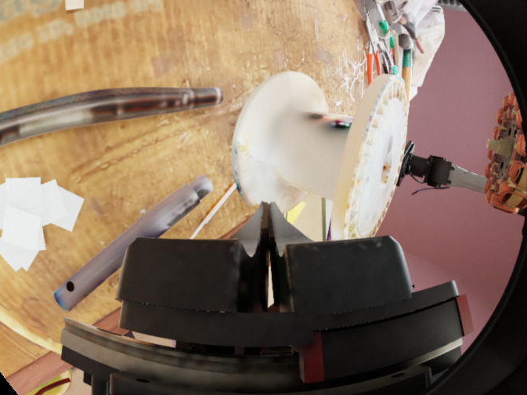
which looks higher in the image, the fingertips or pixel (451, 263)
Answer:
The fingertips.
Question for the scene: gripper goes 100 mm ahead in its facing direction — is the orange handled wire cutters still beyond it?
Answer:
Yep.
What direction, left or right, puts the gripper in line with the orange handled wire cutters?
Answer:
Right.
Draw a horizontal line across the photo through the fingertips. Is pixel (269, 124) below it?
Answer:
Nope.
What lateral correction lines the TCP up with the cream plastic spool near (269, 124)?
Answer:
3 mm to the right.
